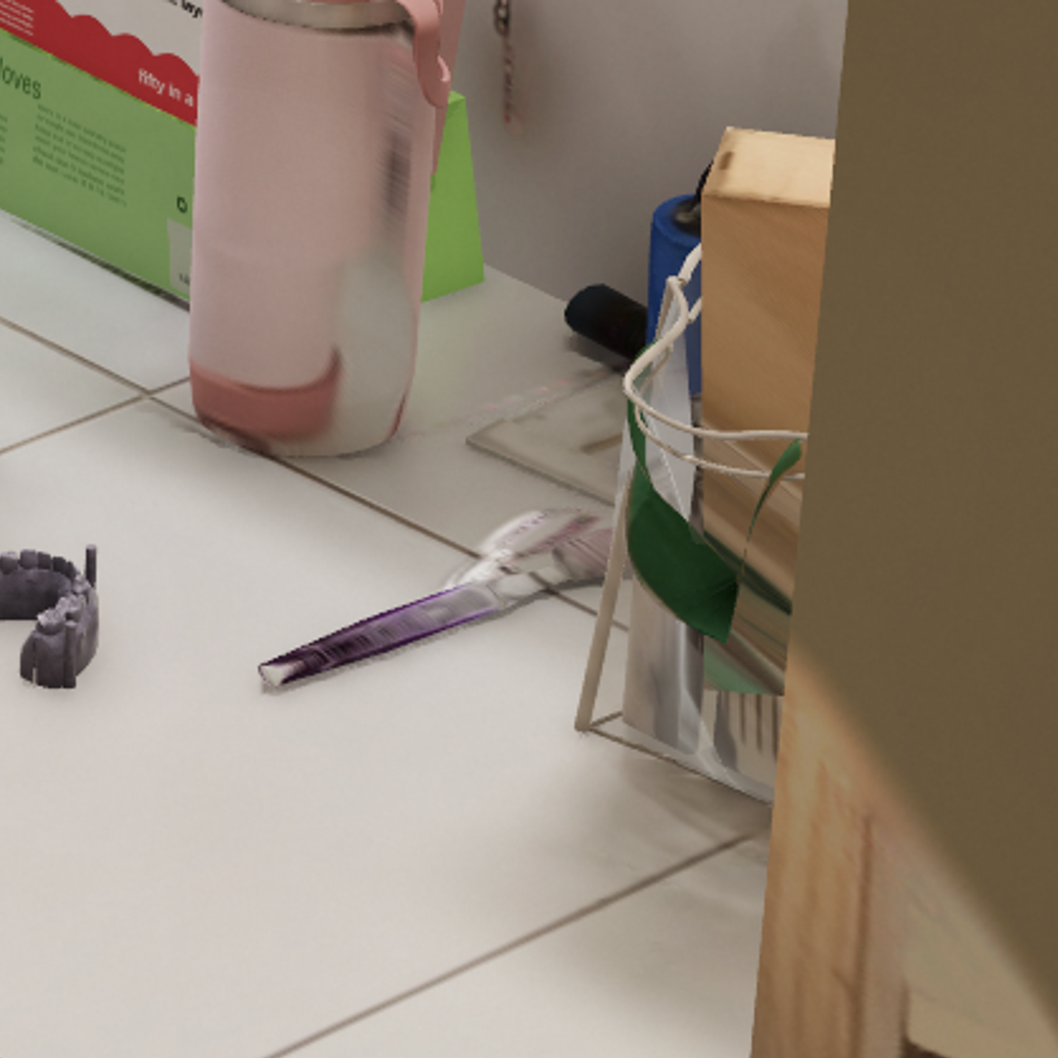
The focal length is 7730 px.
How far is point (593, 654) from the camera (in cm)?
281.6
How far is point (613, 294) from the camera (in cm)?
311.9
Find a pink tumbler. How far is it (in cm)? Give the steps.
Position in the image: (355, 216)
Opposite edges: (192, 222), (427, 231)
Apparent span = √((427 − 192)² + (231 − 222)²) = 235 px
Actual span ≈ 9.1 cm
Distance = focal length × actual span / apparent span = 7730 × 9.1 / 235 = 299.3 cm
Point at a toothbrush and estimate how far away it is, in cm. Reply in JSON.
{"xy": [479, 603], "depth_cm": 290.6}
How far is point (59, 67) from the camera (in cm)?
317.3
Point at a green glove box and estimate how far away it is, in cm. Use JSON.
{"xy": [59, 127], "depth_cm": 318.2}
